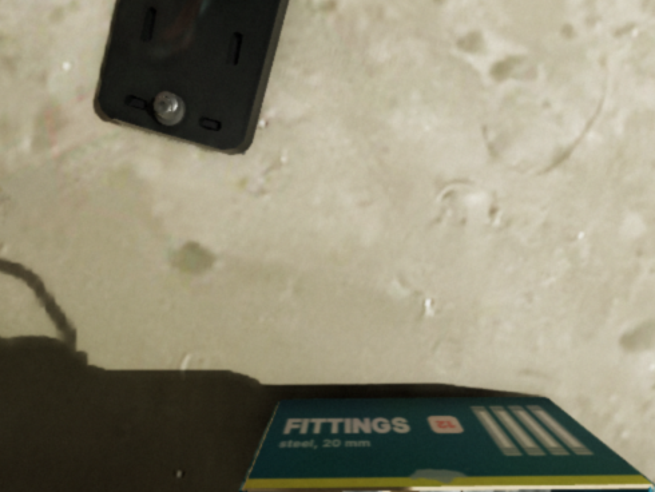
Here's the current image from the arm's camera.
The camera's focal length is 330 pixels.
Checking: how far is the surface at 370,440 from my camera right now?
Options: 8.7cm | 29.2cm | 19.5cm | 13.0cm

13.0cm

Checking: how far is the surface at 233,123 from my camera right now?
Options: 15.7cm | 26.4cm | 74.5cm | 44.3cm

15.7cm

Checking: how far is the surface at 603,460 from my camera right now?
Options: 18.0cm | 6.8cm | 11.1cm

11.1cm

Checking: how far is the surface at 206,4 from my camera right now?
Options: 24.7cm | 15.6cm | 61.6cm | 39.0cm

15.6cm

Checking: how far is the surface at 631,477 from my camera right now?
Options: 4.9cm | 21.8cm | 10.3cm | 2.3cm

10.3cm

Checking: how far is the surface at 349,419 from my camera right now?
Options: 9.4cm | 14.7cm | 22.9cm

14.7cm

